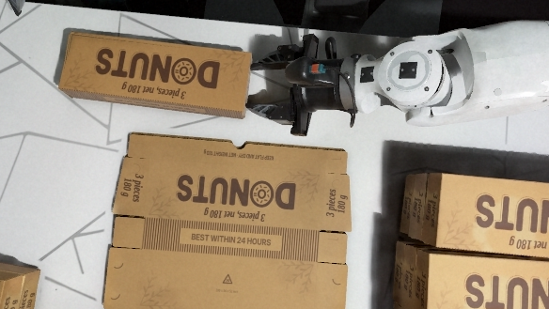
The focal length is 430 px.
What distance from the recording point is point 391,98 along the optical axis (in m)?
0.515

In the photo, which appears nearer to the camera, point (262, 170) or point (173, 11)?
point (262, 170)

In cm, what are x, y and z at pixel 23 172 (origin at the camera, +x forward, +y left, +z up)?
(69.6, 40.0, -2.9)

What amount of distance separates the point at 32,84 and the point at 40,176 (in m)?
0.149

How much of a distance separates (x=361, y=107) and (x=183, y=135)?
298 millimetres

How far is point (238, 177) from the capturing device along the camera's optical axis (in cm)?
68.7

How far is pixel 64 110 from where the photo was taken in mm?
706

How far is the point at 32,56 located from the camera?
713 millimetres

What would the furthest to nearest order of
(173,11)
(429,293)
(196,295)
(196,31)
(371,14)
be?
(371,14) > (173,11) > (196,31) > (196,295) > (429,293)

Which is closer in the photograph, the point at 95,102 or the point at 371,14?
the point at 95,102

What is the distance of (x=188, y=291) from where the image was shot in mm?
670

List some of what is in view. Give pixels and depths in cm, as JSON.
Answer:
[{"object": "brown donut box", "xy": [150, 62], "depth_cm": 66.4}]

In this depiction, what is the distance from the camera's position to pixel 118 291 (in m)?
0.666

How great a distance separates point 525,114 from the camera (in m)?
0.716

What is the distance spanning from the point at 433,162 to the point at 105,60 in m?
0.544

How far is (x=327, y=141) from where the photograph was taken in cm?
70.7

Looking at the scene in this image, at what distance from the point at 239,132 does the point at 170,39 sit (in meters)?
0.192

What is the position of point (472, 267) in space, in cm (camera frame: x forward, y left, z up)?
(53.7, -24.8, -14.2)
